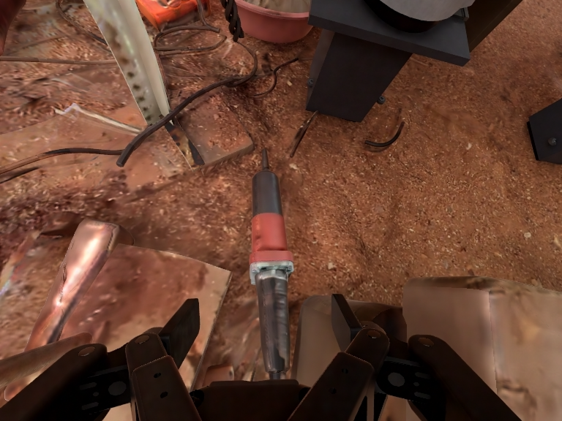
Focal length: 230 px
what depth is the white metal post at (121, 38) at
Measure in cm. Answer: 27.7
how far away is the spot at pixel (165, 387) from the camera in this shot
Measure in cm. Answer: 6.9
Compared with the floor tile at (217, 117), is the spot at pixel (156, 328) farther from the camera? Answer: no
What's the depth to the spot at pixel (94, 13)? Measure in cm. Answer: 24.2
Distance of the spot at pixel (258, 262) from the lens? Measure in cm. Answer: 31.0
